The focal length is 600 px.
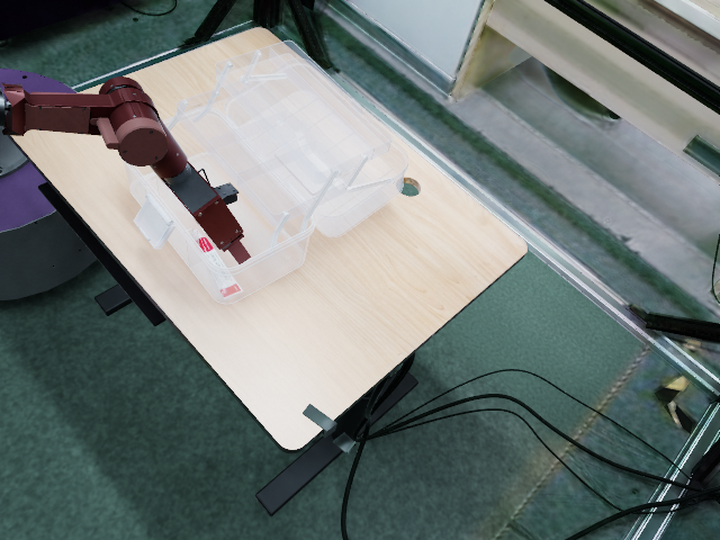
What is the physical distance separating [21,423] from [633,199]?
202.5cm

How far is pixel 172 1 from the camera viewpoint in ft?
7.72

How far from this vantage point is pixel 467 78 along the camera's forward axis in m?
2.23

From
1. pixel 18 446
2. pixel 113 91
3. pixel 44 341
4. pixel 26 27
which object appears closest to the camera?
pixel 113 91

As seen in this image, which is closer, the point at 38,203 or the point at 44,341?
the point at 38,203

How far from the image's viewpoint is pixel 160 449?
4.518ft

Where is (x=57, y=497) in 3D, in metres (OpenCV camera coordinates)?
(-0.651, 0.491, 1.284)

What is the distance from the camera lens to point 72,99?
0.63m

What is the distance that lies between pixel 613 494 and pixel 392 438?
0.58 m

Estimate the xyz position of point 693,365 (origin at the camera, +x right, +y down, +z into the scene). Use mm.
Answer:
(977, 278, 1744)

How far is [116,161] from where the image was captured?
105.5 centimetres

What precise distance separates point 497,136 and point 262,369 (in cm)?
163.2

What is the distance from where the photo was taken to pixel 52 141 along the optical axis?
3.464 feet

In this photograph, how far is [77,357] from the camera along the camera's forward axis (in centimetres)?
146.8

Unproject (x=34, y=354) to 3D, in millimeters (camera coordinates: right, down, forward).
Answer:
(-794, 207, 1453)

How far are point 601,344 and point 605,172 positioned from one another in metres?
0.77

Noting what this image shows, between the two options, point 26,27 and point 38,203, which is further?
point 26,27

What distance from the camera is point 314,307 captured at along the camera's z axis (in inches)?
37.60

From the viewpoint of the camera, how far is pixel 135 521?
4.211ft

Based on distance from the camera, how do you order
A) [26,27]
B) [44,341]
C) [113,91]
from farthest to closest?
[26,27], [44,341], [113,91]

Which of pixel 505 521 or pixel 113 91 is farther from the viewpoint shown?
pixel 505 521

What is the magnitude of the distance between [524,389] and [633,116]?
911mm

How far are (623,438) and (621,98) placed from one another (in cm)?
100.8
